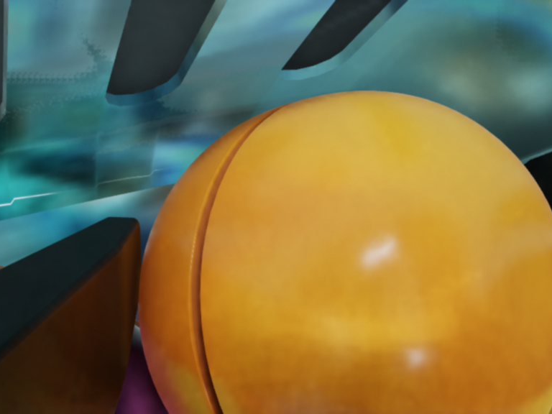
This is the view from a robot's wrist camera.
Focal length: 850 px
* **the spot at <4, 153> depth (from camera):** 14.1 cm
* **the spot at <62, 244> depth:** 9.7 cm
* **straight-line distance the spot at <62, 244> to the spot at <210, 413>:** 2.6 cm
